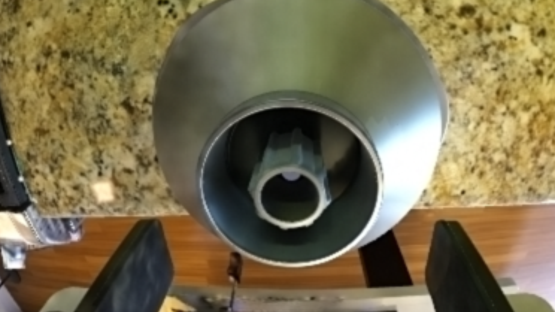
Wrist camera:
In the gripper frame, the vertical correction needed to align with the surface at (x=409, y=64) is 1.8 in up.
The straight-line distance between the gripper tips and the gas stovetop at pixel (x=3, y=161) is 14.8 in.
Relative to the gripper, the surface at (x=121, y=166) is on the left.
The lateral shift required before the jaws line up with the surface at (x=409, y=64) is 1.6 in right.
Depth-wise, along the approach, the surface at (x=121, y=166) lies in front of the fingers by 6.8 in.
To be level with the surface at (x=409, y=64), the gripper must still advance 1.6 in.
